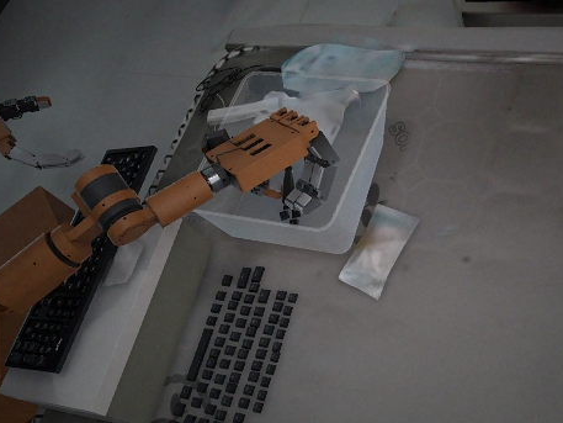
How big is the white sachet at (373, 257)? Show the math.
Actual size ≈ 15.3 cm
Endpoints: (358, 288), (398, 210)
Size in pixels = √((398 − 358)² + (288 − 210)²) = 88 px
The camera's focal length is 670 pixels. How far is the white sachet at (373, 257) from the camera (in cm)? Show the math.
Depth = focal length × actual size / size in pixels = 670 × 15.3 / 88 = 116.5 cm
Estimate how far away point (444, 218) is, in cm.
112.8
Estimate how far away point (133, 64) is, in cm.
232.5
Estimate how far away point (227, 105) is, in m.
1.414
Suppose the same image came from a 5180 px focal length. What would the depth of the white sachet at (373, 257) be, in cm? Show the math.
Depth = focal length × actual size / size in pixels = 5180 × 15.3 / 88 = 900.6 cm
